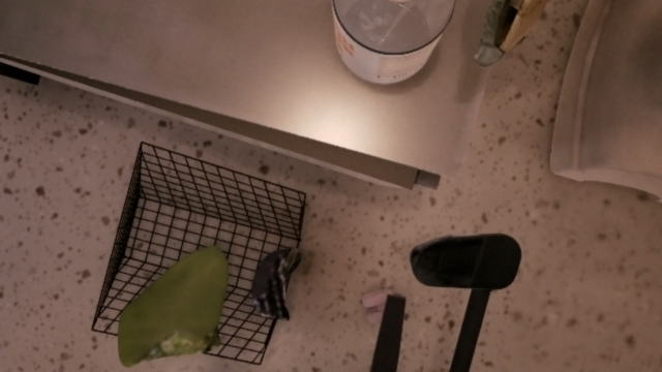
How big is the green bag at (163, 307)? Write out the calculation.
Actual span ~ 18.6 cm
Edges: (120, 316), (225, 295)
Span in the image = sqrt((225 - 120)**2 + (316 - 295)**2) = 107 px
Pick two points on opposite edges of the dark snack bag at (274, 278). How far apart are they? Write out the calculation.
Actual span ~ 12.5 cm
Edges: (267, 317), (281, 249)
Span in the image = sqrt((281 - 267)**2 + (317 - 249)**2) = 69 px
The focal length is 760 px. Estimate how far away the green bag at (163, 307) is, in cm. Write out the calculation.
Depth = focal length * actual span / span in the image = 760 * 18.6 / 107 = 132.1 cm
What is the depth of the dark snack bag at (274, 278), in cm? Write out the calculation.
Depth = focal length * actual span / span in the image = 760 * 12.5 / 69 = 137.7 cm
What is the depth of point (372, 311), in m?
1.348
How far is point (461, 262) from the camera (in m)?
0.719
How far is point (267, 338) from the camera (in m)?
1.345
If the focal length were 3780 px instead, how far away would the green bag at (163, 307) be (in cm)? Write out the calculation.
Depth = focal length * actual span / span in the image = 3780 * 18.6 / 107 = 657.1 cm
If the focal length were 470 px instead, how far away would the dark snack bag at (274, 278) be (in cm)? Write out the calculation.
Depth = focal length * actual span / span in the image = 470 * 12.5 / 69 = 85.1 cm
